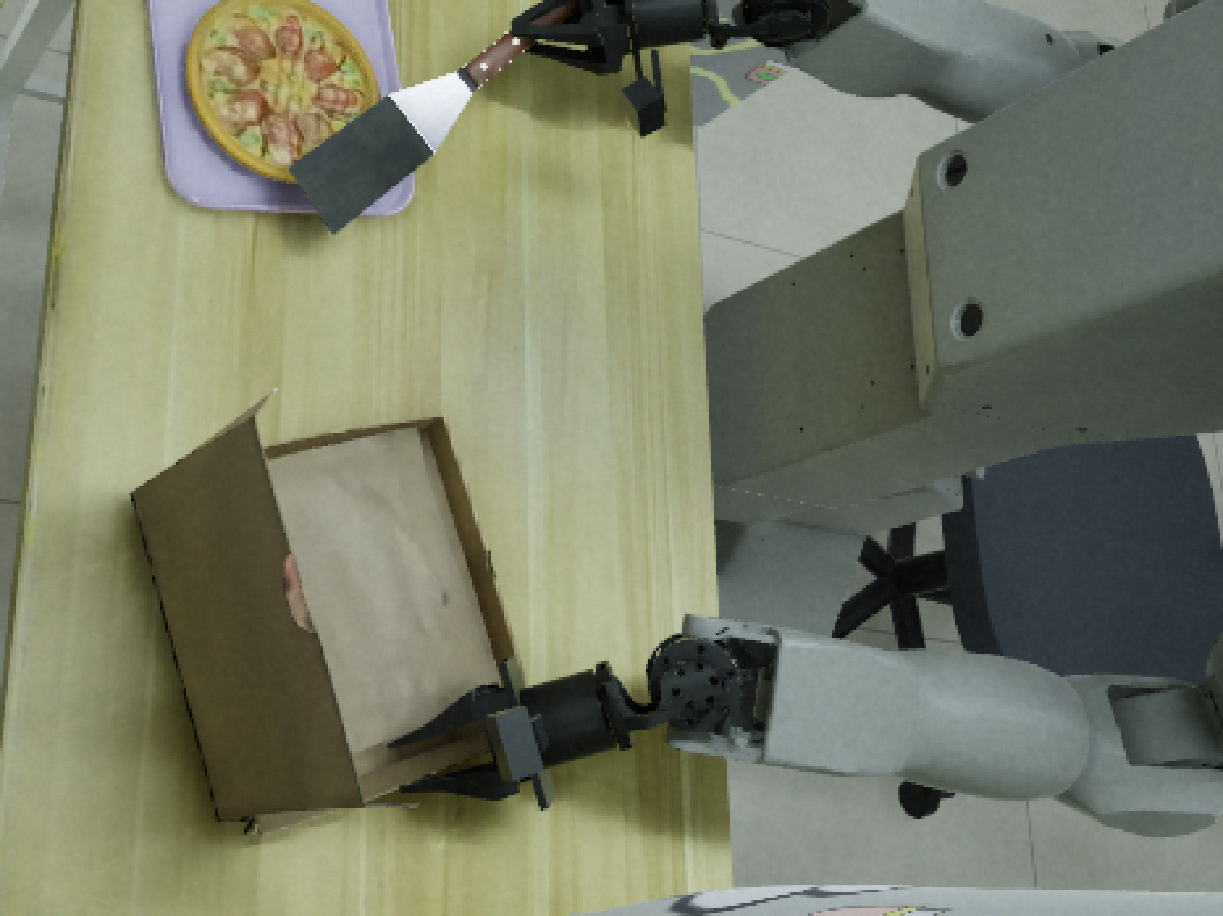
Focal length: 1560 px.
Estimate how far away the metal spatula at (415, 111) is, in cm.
128.1
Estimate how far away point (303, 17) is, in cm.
129.5
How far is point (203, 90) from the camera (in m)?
1.226
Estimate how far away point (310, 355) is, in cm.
121.6
